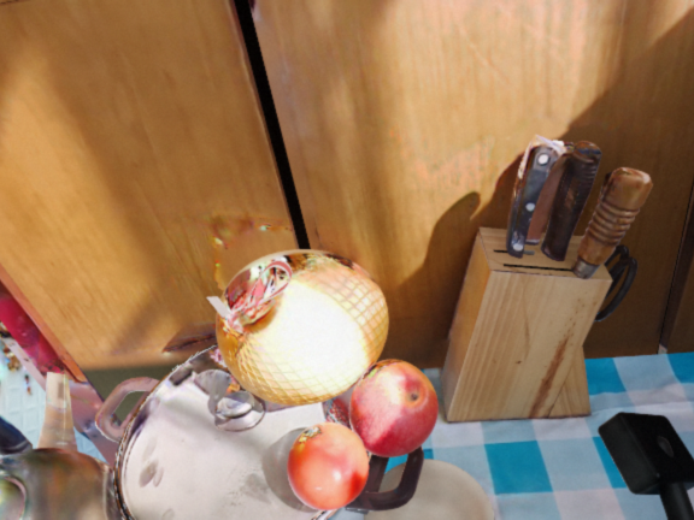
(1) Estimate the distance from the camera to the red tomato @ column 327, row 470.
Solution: 41.4 cm
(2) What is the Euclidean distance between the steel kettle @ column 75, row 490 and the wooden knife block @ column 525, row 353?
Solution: 44.1 cm
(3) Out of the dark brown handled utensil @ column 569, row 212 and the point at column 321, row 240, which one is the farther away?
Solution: The point at column 321, row 240
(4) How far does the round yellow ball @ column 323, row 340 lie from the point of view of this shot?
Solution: 44.1 cm
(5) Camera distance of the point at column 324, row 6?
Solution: 39.6 cm
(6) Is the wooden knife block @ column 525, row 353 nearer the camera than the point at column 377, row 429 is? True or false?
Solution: False
